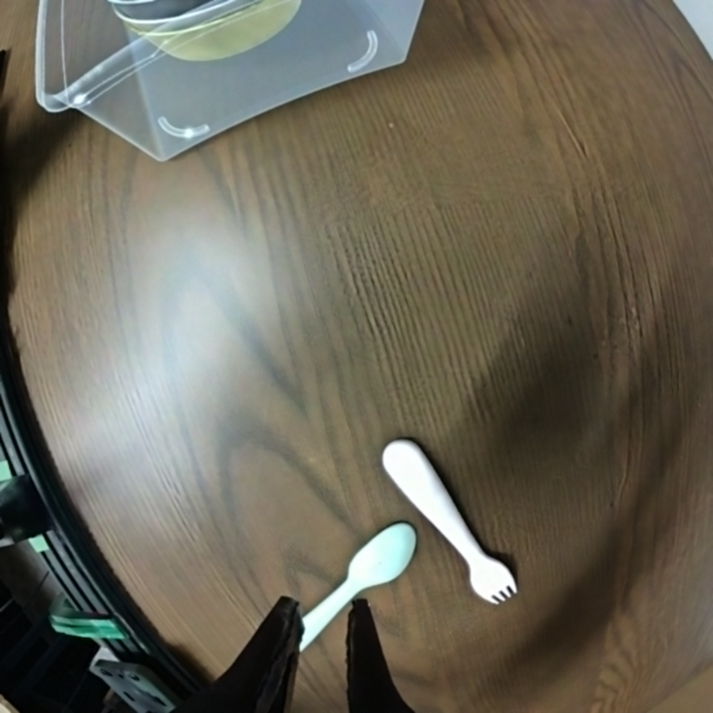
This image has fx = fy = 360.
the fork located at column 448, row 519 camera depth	7.5 in
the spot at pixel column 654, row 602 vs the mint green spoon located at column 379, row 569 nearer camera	The mint green spoon located at column 379, row 569
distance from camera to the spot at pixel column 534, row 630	8.6 in
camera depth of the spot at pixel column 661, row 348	7.6 in
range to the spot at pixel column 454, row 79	6.8 in
